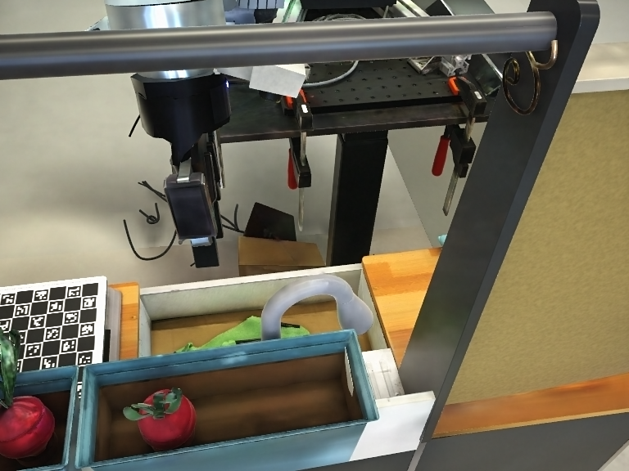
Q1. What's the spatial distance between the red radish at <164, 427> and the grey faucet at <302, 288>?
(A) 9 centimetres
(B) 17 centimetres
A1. B

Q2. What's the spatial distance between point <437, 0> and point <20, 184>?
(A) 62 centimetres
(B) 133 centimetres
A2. B

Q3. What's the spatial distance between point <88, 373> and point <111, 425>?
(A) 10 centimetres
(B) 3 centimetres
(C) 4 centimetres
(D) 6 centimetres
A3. D

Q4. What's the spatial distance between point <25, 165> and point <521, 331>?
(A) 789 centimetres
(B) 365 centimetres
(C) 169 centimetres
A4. C

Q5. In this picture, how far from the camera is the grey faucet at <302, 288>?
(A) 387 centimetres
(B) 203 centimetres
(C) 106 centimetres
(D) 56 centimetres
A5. D

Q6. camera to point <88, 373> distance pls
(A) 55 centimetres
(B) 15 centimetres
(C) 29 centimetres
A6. A

